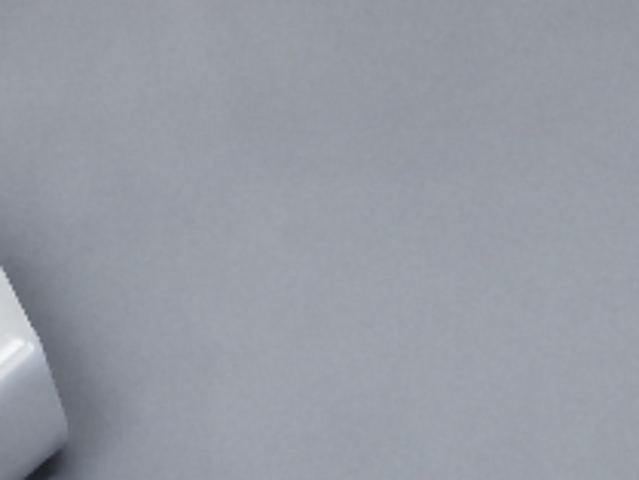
| lens-to-spot at (139, 62) distance | 19.4cm. |
| real distance the spot at (139, 62) to the spot at (392, 35) | 2.5cm. |
| depth reading for the spot at (313, 191) | 17.4cm. |
| d(the spot at (554, 252), the spot at (117, 347)) | 3.6cm. |
| the spot at (172, 123) / the spot at (313, 191) distance | 1.8cm. |
